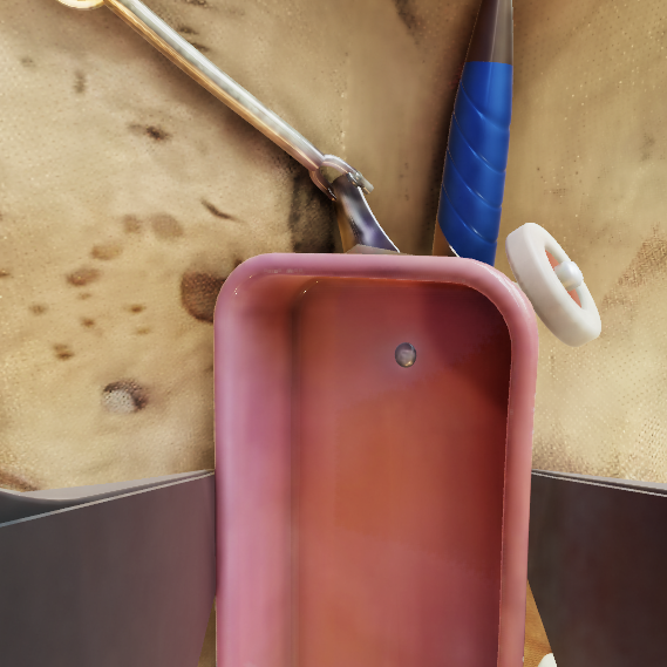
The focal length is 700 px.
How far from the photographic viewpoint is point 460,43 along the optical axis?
0.397ft

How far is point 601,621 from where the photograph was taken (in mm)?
86

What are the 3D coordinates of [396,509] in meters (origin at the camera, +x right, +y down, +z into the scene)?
(0.010, 0.029, 0.114)

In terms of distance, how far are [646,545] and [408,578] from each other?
0.159 feet

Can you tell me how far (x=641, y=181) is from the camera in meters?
0.144

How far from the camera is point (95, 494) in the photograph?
0.067 m

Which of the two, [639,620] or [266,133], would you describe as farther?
[266,133]

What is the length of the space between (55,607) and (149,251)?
6.8 cm

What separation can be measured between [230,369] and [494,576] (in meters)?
0.051

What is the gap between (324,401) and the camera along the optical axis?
11.9 centimetres

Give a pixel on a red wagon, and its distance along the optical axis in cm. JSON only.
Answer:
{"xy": [386, 474], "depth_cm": 11.4}

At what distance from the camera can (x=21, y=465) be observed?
115 millimetres

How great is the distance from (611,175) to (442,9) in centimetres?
5.1

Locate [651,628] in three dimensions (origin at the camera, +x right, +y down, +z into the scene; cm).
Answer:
(3.3, 3.1, 7.4)

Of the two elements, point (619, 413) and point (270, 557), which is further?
point (619, 413)

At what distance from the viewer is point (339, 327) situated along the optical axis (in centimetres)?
11.6

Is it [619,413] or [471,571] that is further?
[619,413]

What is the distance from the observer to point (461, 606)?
10.9 cm
